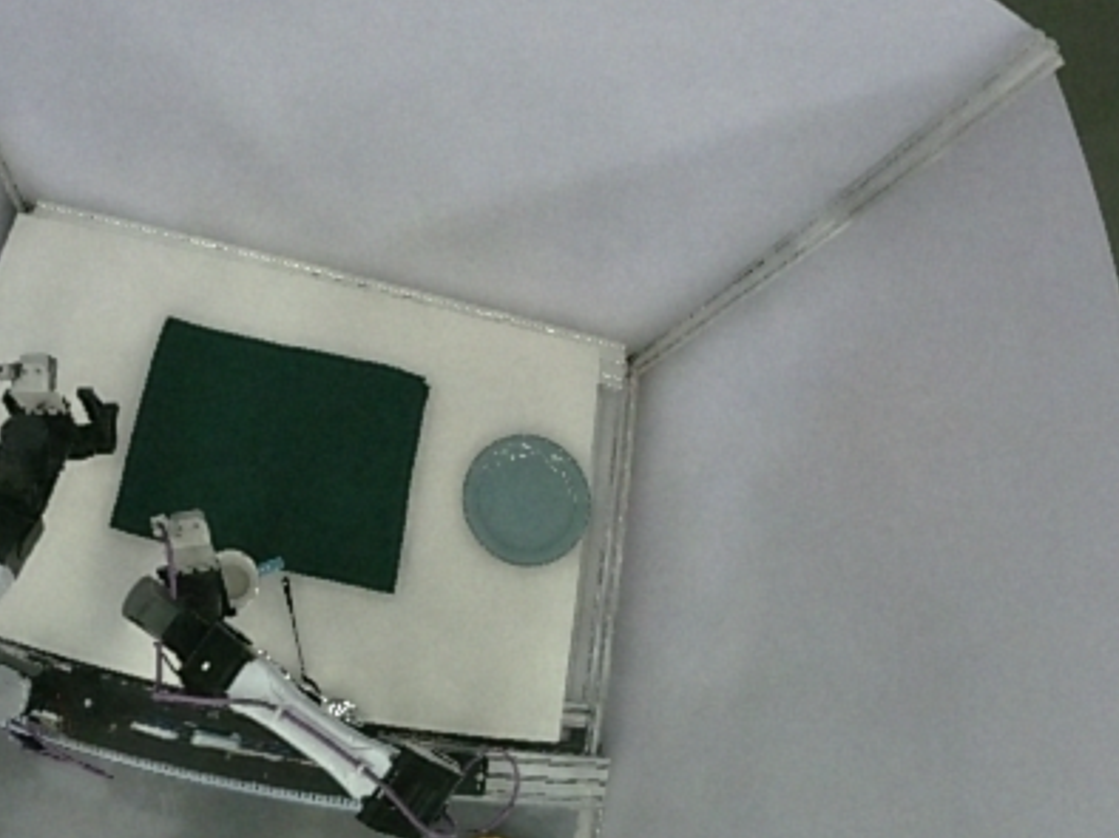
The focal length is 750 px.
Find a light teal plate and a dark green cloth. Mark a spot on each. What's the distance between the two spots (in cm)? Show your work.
Light teal plate: at (523, 478), depth ~ 124.2 cm
Dark green cloth: at (305, 490), depth ~ 113.6 cm
Offset in the image plane ~ 34.3 cm
Depth offset = 124.2 - 113.6 = 10.6 cm
Straight-line distance = sqrt(offset in the image plane**2 + depth offset**2) = sqrt(34.3**2 + 10.6**2) = 35.9 cm
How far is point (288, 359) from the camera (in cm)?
119.2
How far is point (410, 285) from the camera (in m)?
1.31
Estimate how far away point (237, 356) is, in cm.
116.8
